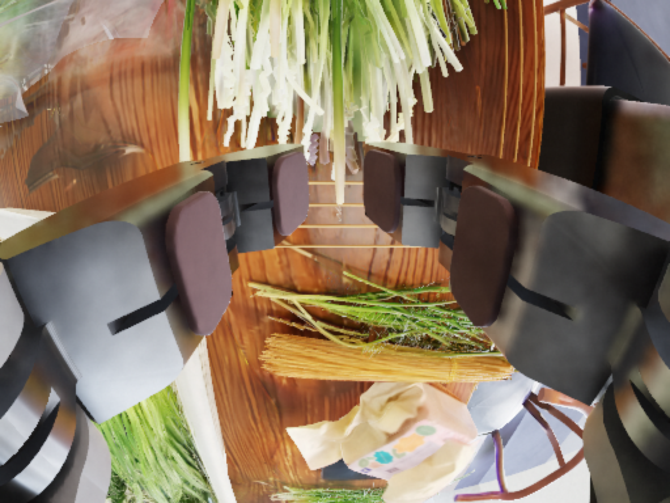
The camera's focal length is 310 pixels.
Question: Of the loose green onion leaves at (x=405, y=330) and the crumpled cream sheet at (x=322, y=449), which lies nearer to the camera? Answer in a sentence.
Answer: The nearer to the camera, of the loose green onion leaves at (x=405, y=330) and the crumpled cream sheet at (x=322, y=449), is the loose green onion leaves.

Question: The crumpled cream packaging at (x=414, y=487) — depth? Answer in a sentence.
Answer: From where the picture was taken, the crumpled cream packaging at (x=414, y=487) is about 25.5 centimetres away.

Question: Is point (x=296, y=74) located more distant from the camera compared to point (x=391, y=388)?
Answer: no

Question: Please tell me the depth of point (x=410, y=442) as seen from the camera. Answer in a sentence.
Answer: The camera depth at point (x=410, y=442) is 25.4 centimetres.

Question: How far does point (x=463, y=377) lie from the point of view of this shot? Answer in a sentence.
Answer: The z-distance from the camera to point (x=463, y=377) is 26.1 centimetres.

